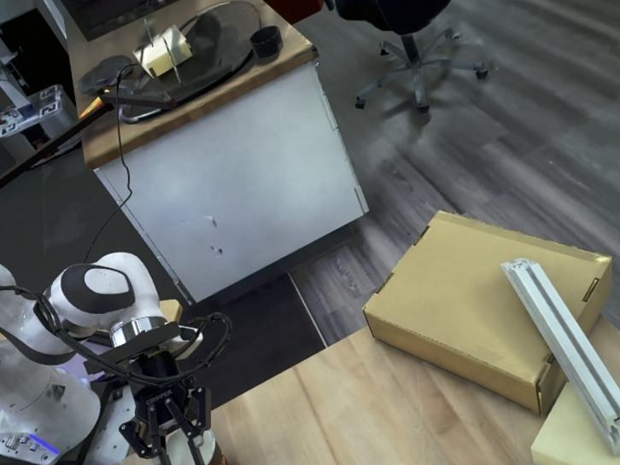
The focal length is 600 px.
Distance, the silver metal bar located at (554, 321) to the spot at (238, 409) (feet)? 1.8 feet
Distance of the spot at (373, 436) relative to the spot at (267, 371) (feet)? 4.3 feet
How far away does the silver metal bar located at (554, 321) sit from the point where this was shot (feet)? 2.7 feet
